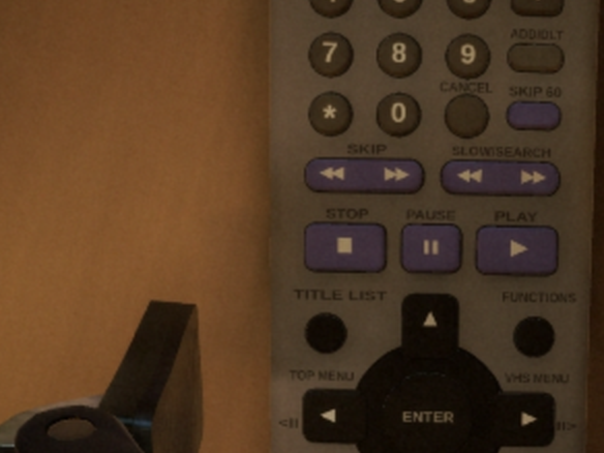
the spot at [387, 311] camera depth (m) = 0.184
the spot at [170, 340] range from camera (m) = 0.154
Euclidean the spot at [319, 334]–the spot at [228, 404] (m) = 0.037
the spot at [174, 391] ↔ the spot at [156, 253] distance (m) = 0.062
